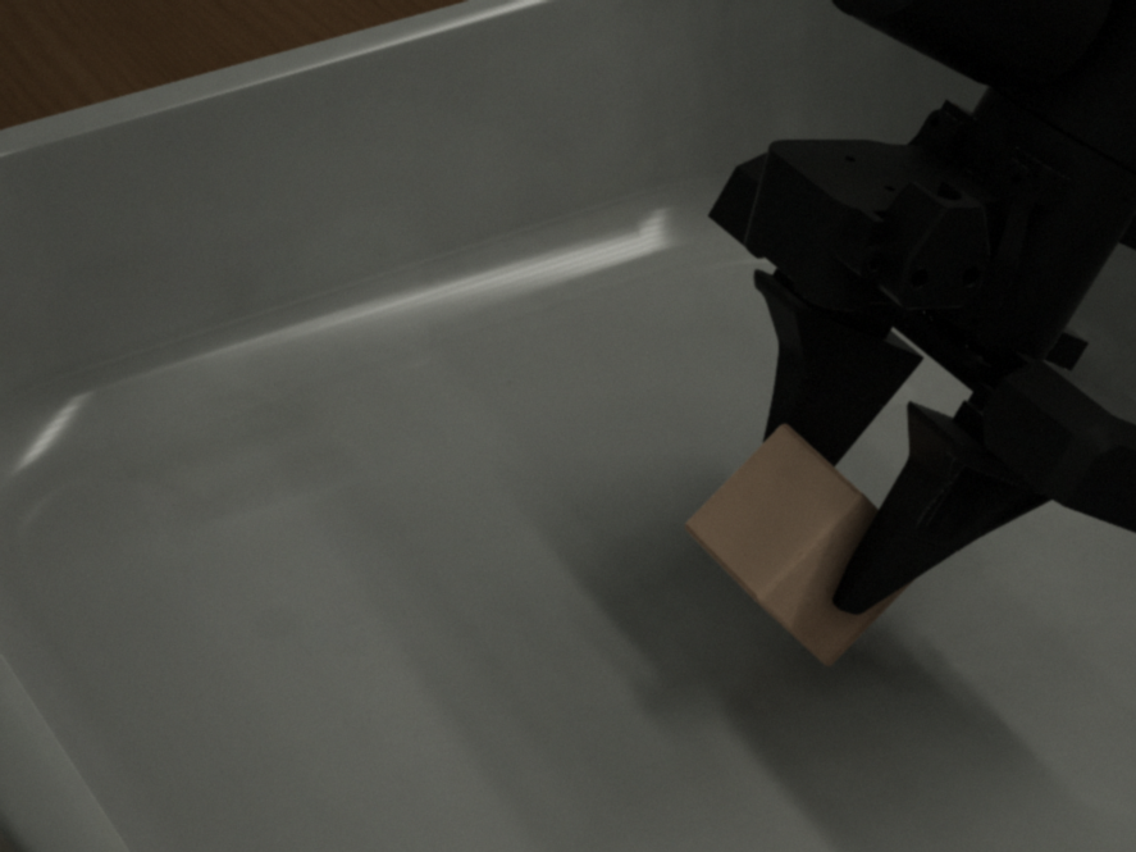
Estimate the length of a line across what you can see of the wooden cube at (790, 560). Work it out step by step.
True size ≈ 4.5 cm
Opposite edges: (753, 599), (859, 490)
Size in the image = √((859 − 753)² + (599 − 490)²) = 152 px
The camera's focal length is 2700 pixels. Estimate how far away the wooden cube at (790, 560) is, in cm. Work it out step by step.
Distance from the camera = focal length × true size / size in the image = 2700 × 4.5 / 152 = 79.9 cm
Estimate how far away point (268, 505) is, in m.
0.933
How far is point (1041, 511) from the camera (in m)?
0.917
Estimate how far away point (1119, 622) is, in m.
0.866
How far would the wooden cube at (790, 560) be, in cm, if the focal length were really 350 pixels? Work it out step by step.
Distance from the camera = focal length × true size / size in the image = 350 × 4.5 / 152 = 10.4 cm
